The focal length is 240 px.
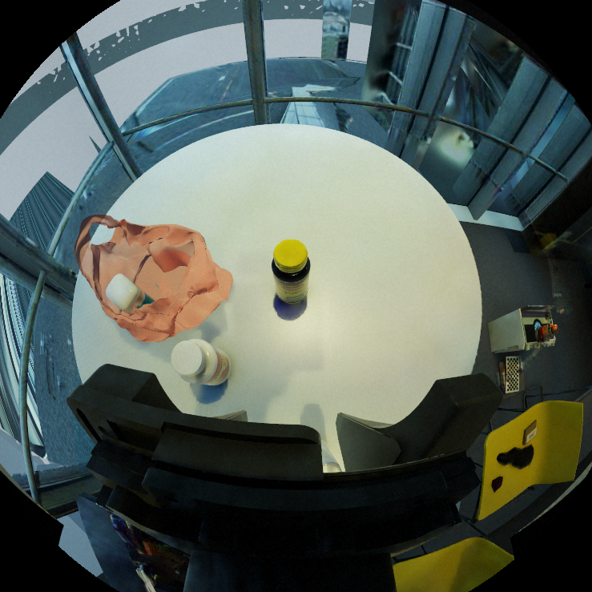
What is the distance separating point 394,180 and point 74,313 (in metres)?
0.79

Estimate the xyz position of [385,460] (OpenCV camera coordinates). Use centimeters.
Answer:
(3.3, 6.0, 6.7)

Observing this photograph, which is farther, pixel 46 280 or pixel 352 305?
pixel 46 280

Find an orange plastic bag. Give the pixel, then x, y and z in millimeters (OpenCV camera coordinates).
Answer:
[199,292], at (-114, -4, 262)

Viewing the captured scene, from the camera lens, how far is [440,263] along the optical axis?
39.4 cm

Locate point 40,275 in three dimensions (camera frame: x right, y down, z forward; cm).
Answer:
(-102.8, -8.1, 54.6)

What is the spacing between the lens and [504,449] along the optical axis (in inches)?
20.31

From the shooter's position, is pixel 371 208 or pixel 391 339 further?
pixel 371 208

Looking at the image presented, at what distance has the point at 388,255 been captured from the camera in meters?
0.40

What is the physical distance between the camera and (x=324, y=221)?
1.401 ft

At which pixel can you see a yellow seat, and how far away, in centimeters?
[505, 438], 52.4 centimeters

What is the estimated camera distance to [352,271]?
386 mm

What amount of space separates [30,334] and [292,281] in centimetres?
102.9

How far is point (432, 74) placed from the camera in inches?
29.80

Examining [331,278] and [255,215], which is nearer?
[331,278]

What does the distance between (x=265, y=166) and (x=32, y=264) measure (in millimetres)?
977

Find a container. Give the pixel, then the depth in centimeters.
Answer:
[127, 294], 26.2 centimeters

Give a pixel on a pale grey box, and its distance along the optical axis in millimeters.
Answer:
(508, 339), 1181 millimeters

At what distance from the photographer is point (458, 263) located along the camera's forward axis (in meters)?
0.40

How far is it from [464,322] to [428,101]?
4.585ft

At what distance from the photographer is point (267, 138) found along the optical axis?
0.55 metres
